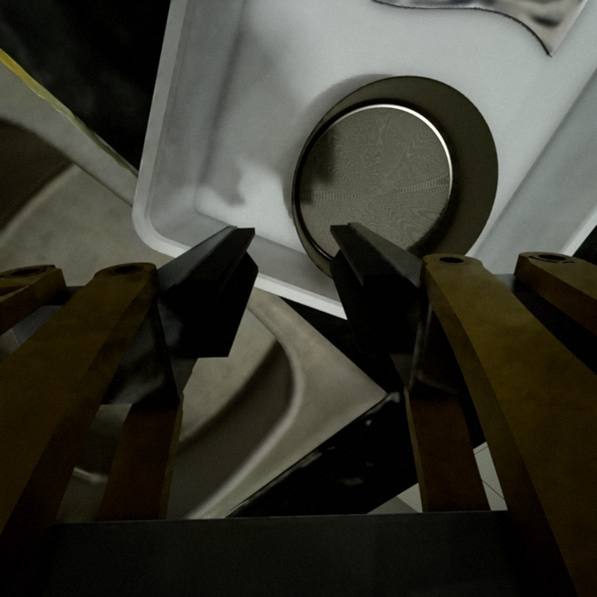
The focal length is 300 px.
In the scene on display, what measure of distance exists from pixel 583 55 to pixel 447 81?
8.1 centimetres

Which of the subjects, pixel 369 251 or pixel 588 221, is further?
pixel 588 221

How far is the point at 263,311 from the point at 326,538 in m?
0.232

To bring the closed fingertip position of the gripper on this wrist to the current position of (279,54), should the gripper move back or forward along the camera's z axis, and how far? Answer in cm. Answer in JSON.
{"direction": "forward", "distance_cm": 4.6}

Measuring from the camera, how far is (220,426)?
456 millimetres

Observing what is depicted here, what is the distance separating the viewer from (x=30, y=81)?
18.2 centimetres

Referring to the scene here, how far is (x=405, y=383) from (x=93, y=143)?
240 millimetres

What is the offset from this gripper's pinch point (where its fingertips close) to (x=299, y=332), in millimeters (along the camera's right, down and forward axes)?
(3, 50, 125)

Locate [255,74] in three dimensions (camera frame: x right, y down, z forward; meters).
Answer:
(-0.026, -0.135, 0.181)

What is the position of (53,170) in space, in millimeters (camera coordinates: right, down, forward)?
(-284, -148, 347)

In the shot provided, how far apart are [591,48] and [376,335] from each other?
0.810ft

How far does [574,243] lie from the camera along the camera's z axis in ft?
0.559

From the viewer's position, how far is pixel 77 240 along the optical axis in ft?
1.305

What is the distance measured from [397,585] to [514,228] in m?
0.242

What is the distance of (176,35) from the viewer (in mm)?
131

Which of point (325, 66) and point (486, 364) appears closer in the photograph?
point (486, 364)

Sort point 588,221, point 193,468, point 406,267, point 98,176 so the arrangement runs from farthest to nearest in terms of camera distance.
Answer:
point 193,468 → point 98,176 → point 588,221 → point 406,267

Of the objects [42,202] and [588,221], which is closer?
[588,221]

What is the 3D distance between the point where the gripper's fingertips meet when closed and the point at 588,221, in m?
0.168

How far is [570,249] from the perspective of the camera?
172mm

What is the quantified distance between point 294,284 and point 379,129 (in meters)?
0.115

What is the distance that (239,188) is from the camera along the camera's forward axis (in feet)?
0.675

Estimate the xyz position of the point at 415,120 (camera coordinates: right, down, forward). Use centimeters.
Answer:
(7.5, -11.3, 19.1)

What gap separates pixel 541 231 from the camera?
18.6cm

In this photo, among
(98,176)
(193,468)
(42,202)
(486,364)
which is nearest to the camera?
(486,364)

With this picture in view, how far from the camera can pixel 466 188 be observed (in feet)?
0.639

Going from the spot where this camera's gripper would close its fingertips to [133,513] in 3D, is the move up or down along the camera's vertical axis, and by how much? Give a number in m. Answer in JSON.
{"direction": "down", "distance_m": 0.051}
